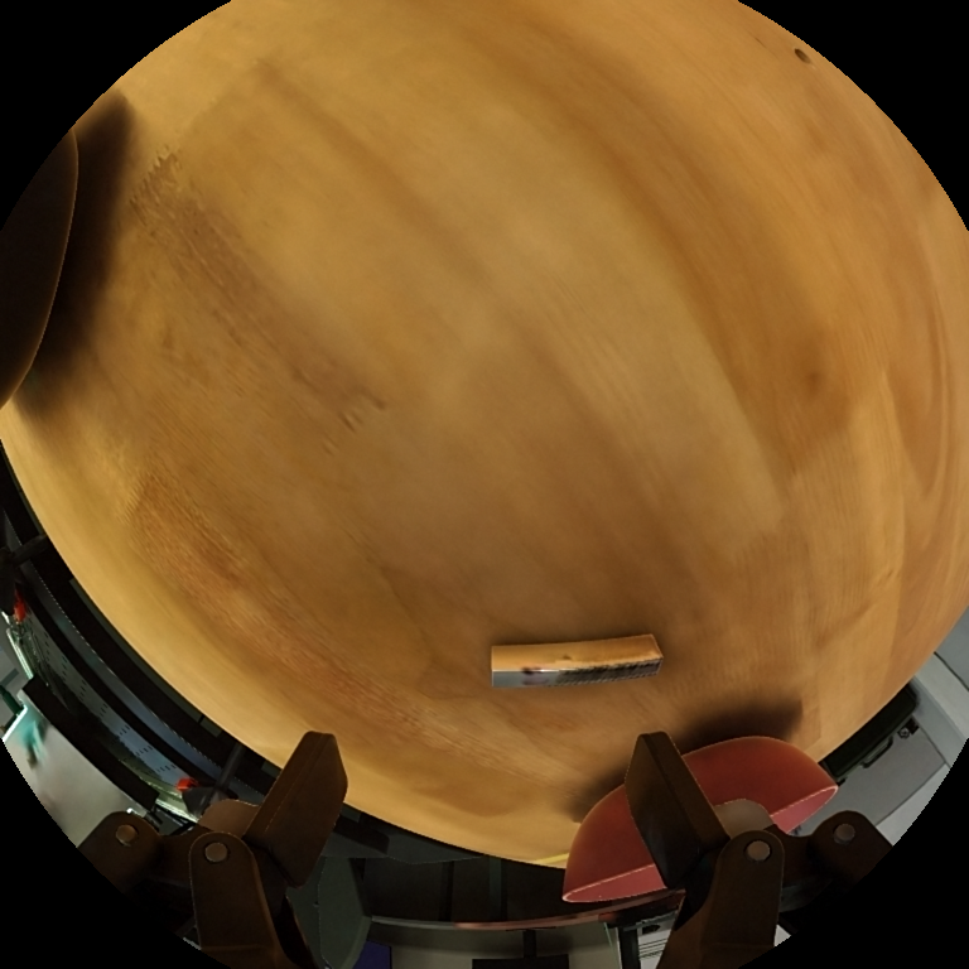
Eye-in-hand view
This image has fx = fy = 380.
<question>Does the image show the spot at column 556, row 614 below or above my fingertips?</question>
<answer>Above</answer>
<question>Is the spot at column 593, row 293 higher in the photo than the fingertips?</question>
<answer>Yes</answer>
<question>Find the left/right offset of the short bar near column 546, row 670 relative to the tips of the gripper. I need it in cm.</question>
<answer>1.9 right</answer>
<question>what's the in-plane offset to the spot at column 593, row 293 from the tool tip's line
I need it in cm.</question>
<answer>2.6 right, 11.5 up</answer>
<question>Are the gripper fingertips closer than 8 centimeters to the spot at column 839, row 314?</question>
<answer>No</answer>
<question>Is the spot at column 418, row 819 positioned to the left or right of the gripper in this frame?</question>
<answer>left</answer>
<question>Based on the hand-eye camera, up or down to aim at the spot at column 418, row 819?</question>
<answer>down</answer>
